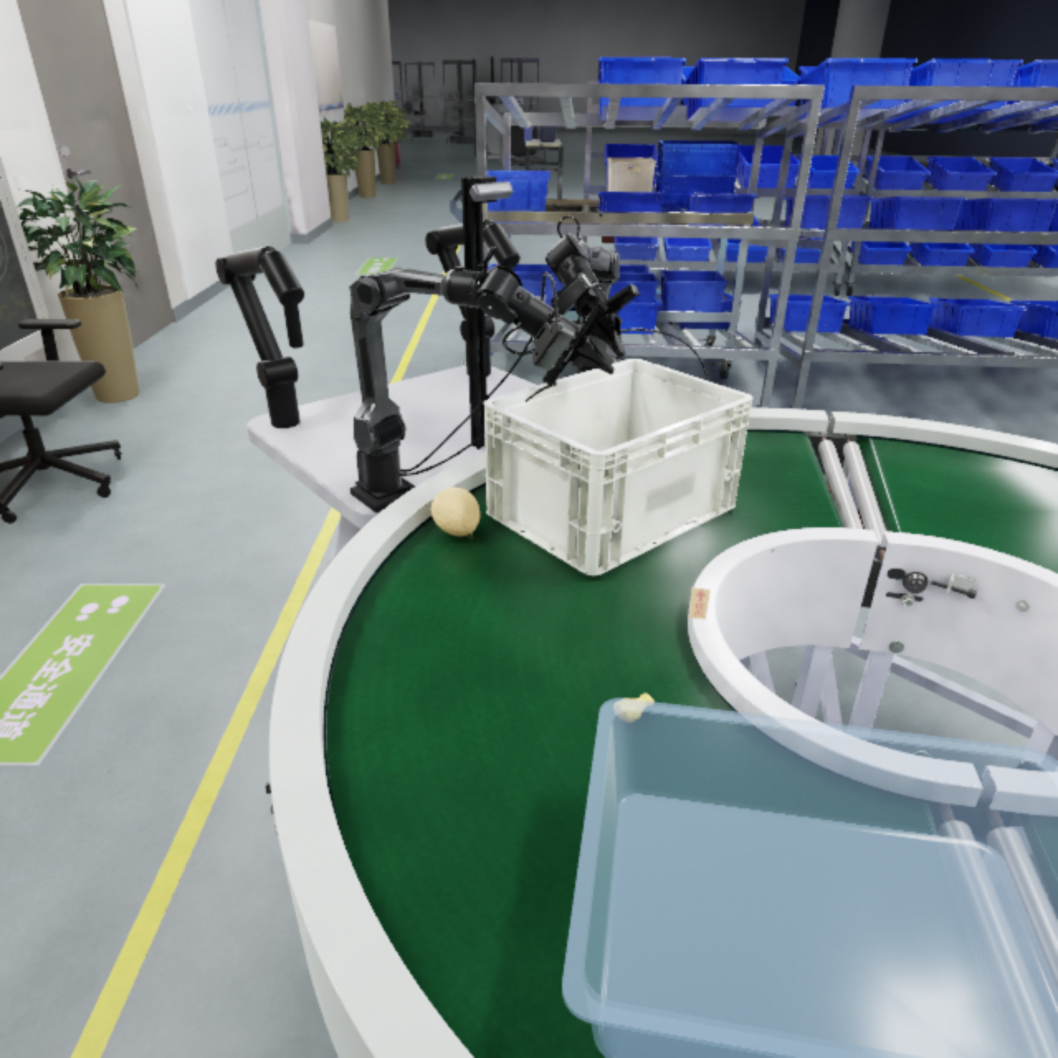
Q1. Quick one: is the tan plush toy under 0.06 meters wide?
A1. no

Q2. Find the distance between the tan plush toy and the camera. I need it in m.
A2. Around 1.38 meters.

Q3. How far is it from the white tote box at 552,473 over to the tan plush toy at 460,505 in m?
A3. approx 0.19 meters

